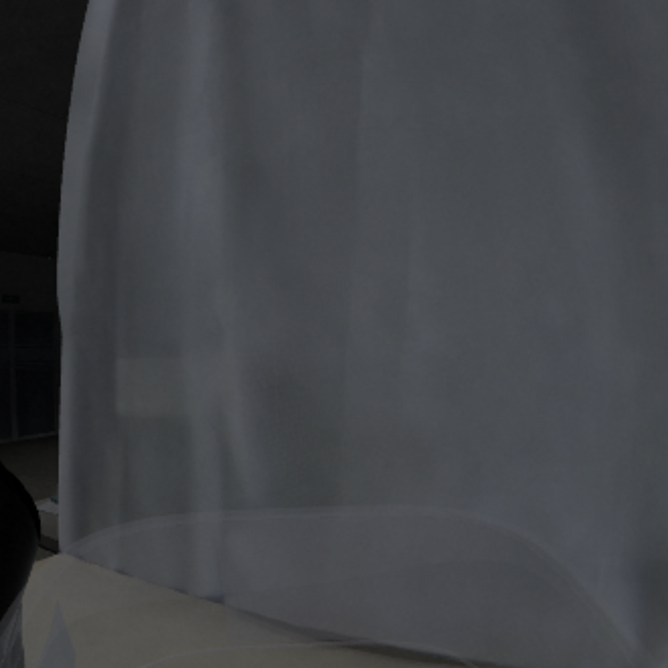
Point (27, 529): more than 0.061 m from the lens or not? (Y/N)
Y
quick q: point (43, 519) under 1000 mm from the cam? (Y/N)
Y
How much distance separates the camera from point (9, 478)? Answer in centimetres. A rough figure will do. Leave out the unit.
13
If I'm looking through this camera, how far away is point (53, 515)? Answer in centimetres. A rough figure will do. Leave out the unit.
80
